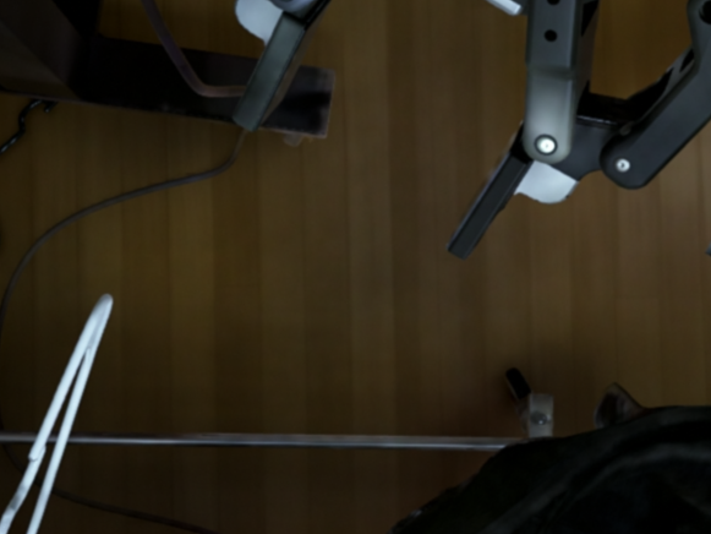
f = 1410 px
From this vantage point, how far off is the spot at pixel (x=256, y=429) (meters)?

It's roughly 1.66 meters from the lens.

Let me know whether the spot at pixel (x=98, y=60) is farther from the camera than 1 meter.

Yes.

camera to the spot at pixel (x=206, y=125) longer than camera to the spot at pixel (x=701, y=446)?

Yes.

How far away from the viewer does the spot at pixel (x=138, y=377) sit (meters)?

Looks like 1.67 meters.

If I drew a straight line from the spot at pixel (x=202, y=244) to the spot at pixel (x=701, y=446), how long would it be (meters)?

My estimate is 1.14 meters.

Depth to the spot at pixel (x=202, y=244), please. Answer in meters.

1.68 meters or so.

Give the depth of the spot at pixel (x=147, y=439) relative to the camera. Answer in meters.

Estimated at 1.55 meters.

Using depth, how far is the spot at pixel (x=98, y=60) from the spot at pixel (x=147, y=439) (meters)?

Somewhere around 0.43 meters.

